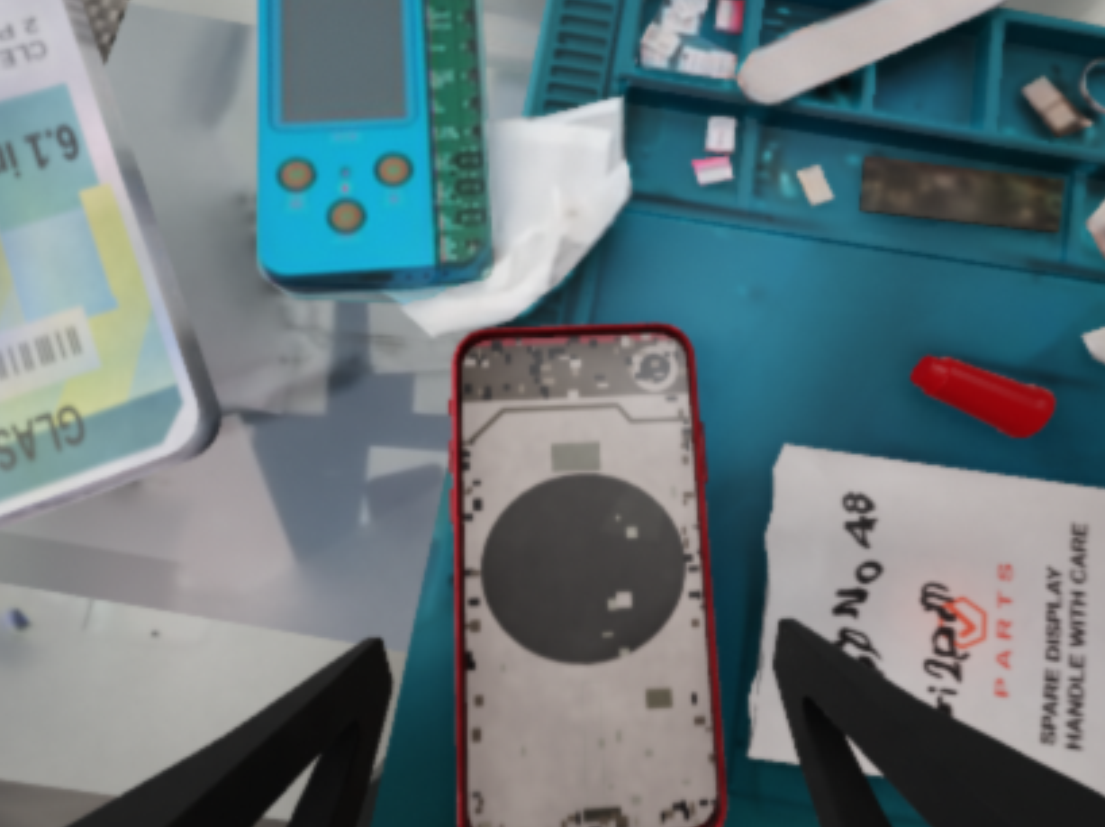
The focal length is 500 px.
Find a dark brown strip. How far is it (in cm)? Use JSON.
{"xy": [1011, 206], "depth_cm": 16.3}
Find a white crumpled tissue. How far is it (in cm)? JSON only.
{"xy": [576, 152], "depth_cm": 15.1}
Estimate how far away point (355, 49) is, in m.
0.153
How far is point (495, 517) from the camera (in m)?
0.144
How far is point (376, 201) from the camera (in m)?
0.148
